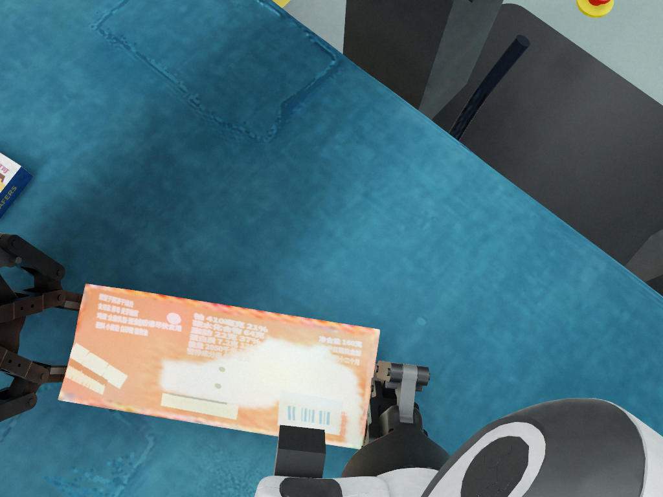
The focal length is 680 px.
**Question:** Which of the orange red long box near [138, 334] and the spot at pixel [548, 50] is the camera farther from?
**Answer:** The spot at pixel [548, 50], it's more distant.

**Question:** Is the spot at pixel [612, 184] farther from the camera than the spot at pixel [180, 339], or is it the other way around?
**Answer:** My answer is the spot at pixel [612, 184].

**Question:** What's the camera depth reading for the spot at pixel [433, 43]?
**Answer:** The spot at pixel [433, 43] sits about 77.4 centimeters away.

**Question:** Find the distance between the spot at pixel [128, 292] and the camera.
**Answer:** 51.7 centimeters or so.

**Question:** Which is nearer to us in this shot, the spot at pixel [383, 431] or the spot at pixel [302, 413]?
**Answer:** The spot at pixel [383, 431], I think.

